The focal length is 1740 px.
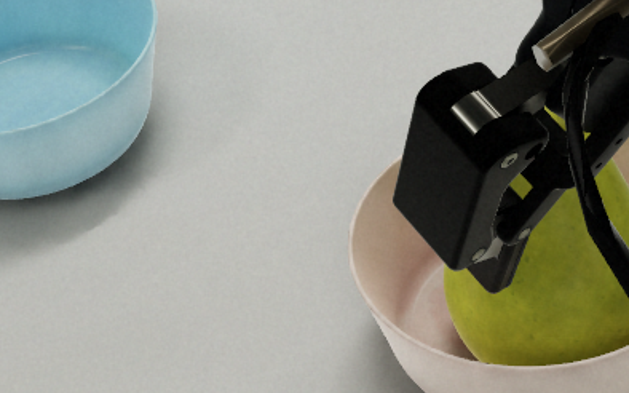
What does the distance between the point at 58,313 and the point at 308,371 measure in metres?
0.100

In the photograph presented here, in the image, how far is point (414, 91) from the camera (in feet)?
2.297

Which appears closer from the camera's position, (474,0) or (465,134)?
(465,134)

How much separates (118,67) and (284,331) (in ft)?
0.559

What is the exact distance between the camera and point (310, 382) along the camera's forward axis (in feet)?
1.947

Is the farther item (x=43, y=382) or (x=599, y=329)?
(x=43, y=382)

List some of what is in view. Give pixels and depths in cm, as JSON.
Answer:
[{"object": "blue bowl", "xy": [56, 91], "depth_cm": 72.4}]

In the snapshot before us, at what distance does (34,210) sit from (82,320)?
0.219ft

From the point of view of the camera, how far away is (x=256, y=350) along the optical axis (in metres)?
0.607

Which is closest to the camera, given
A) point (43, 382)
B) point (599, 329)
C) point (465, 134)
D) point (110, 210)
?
point (465, 134)

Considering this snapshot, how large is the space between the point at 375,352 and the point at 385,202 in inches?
2.03

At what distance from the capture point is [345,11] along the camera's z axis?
0.745m

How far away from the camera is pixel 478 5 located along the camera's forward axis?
2.417 feet

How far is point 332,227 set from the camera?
648 millimetres

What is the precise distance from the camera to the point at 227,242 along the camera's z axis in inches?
25.58

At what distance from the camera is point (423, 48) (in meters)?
0.720

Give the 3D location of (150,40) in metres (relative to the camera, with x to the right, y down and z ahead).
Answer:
(-0.063, -0.060, 0.671)

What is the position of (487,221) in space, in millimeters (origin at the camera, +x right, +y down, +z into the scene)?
(45, 6, 450)
